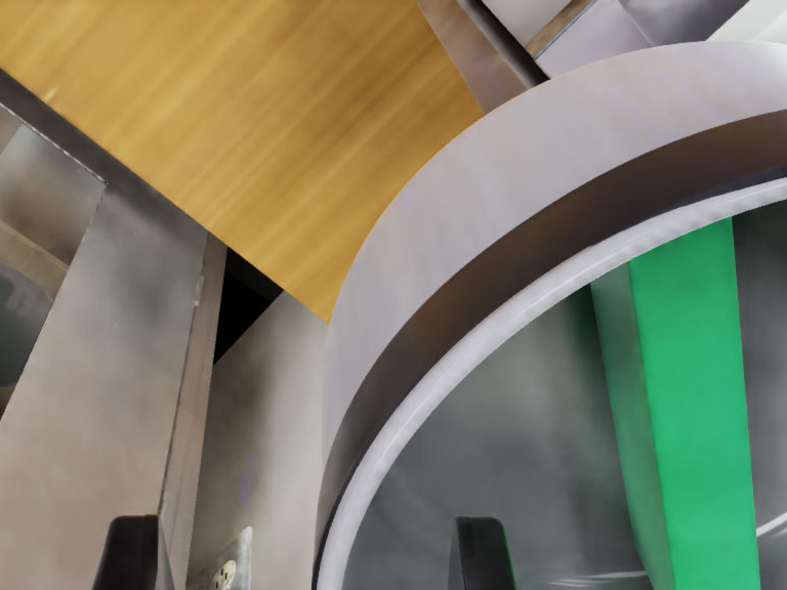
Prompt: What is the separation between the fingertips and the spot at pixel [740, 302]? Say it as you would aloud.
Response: ninety millimetres

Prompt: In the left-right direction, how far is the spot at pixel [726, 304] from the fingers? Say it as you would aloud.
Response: fifty-nine millimetres to the right

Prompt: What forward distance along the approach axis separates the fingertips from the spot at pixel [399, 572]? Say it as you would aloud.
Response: twenty-seven millimetres

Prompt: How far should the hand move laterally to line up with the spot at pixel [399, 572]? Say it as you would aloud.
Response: fifteen millimetres to the right

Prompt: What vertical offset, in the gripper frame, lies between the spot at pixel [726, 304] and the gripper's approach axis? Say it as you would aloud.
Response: thirty-one millimetres up

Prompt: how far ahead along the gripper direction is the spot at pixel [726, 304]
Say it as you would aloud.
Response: eighteen millimetres

